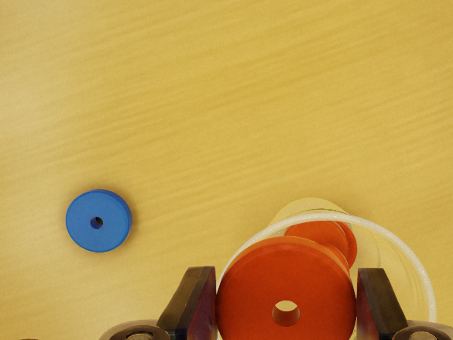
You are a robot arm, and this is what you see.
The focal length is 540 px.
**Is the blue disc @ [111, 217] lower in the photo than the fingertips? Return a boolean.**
false

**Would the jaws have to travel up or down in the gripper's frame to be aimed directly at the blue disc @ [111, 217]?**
down

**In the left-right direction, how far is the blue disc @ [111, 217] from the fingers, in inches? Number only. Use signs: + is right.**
-4.2

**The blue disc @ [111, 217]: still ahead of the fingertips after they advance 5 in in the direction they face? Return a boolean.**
true

